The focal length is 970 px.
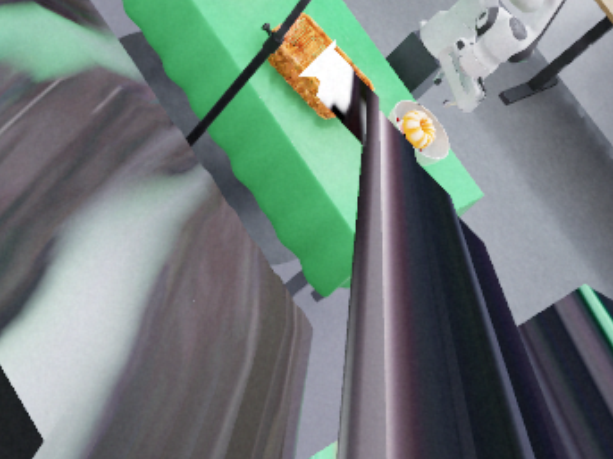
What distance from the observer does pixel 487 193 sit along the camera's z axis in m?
4.366

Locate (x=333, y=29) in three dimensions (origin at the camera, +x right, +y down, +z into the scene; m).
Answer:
(0.080, -0.600, 2.893)

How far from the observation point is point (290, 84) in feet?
8.557

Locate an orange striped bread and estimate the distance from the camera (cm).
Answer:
(415, 131), 270.3 cm

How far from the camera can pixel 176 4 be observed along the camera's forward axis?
8.469 ft

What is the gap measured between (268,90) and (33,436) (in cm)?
106.0

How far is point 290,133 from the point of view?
2.494m

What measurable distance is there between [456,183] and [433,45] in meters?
0.447

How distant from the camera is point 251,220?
3.339m

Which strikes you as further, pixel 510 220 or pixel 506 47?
pixel 510 220

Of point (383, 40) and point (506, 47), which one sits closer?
point (506, 47)

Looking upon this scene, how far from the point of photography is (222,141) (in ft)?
8.550

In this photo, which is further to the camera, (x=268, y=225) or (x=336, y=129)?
(x=268, y=225)

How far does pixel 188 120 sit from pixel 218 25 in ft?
2.939

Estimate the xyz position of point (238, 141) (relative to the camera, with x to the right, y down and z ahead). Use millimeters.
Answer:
(-181, -233, 2582)

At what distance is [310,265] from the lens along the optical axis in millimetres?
2535

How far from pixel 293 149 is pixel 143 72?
3.723 feet

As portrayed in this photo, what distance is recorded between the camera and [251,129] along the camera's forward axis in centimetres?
254.5
